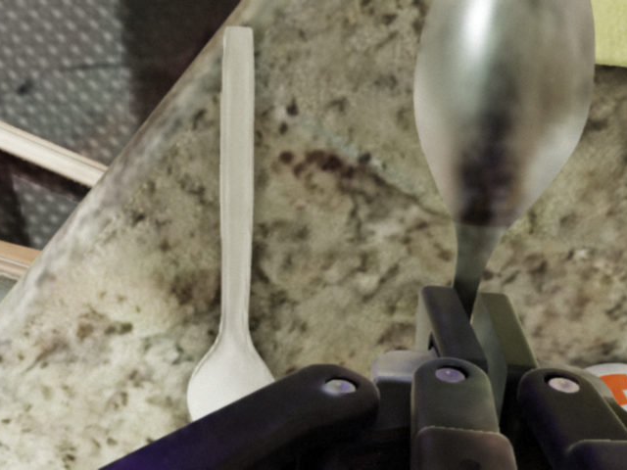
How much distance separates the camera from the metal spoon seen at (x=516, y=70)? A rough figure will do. 14 centimeters
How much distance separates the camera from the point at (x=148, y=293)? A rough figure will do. 31 centimeters
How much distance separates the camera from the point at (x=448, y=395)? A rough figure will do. 11 centimeters
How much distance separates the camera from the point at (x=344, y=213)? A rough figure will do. 29 centimeters
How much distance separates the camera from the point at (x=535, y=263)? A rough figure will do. 29 centimeters
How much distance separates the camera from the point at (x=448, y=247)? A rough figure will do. 29 centimeters
